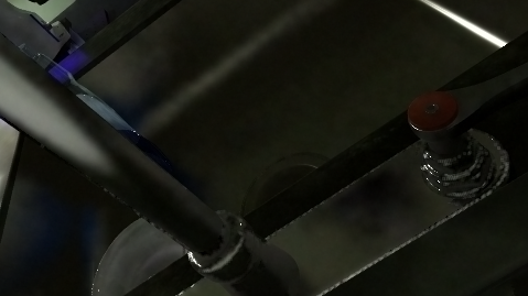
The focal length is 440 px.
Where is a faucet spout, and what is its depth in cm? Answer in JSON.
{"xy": [114, 157], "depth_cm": 13.7}
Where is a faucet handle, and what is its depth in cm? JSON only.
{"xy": [441, 130], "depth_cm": 16.4}
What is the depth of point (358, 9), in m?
0.583
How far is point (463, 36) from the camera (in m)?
0.448
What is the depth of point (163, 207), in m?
0.153
